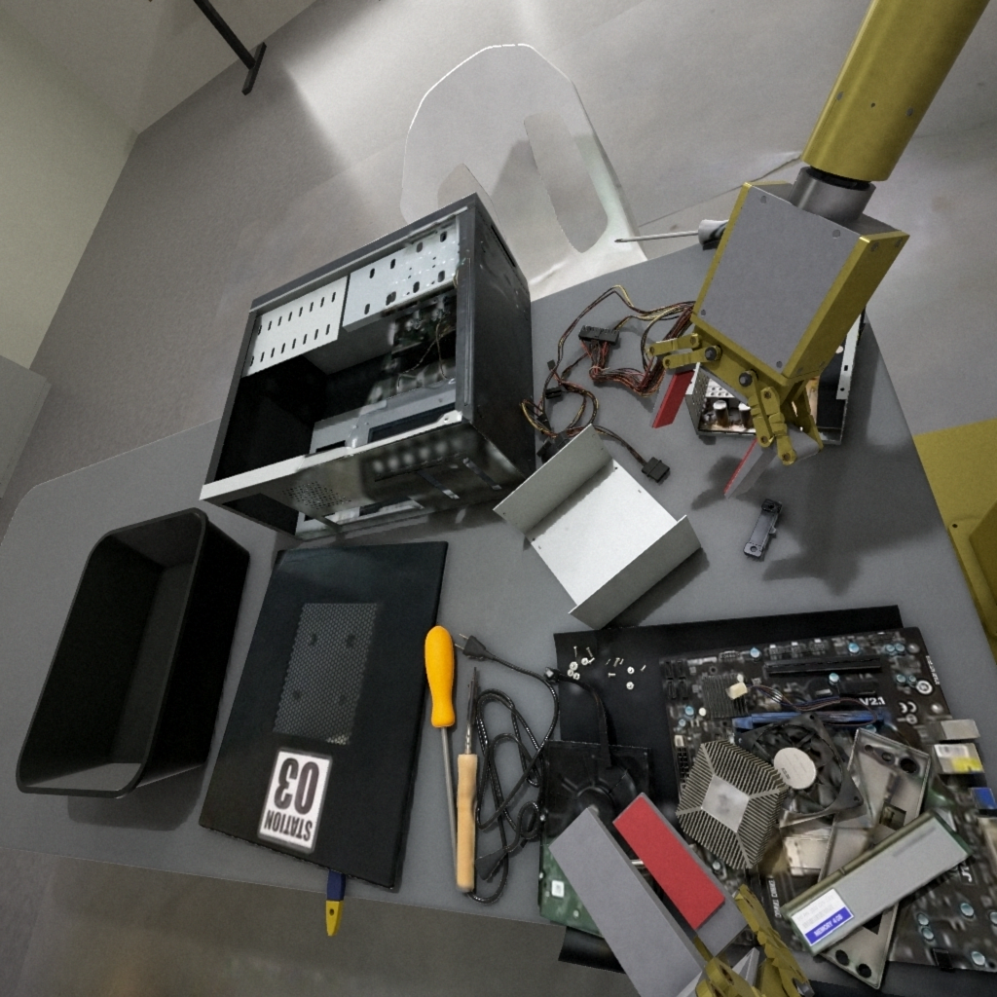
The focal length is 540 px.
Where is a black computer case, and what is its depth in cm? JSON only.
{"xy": [325, 470], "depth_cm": 62.8}
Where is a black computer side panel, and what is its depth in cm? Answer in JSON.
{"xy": [313, 714], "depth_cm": 68.1}
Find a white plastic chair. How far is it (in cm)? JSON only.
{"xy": [485, 137], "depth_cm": 109.9}
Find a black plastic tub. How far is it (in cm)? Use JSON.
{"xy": [142, 694], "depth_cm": 86.1}
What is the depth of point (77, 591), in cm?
86.7
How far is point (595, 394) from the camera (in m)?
0.690
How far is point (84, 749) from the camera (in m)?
0.817
